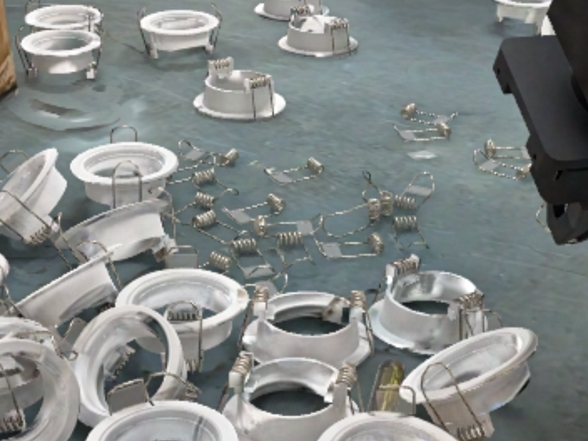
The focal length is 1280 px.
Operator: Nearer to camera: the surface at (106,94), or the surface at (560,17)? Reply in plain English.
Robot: Between the surface at (106,94) and the surface at (560,17), the lens is nearest to the surface at (560,17).
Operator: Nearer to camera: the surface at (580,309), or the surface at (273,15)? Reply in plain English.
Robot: Between the surface at (580,309) and the surface at (273,15), the lens is nearest to the surface at (580,309).
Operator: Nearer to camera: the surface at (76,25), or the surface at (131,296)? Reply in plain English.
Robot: Between the surface at (76,25) and the surface at (131,296), the lens is nearest to the surface at (131,296).
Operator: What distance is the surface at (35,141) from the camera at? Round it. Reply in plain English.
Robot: Measured from the camera, the surface at (35,141) is 86 cm away.
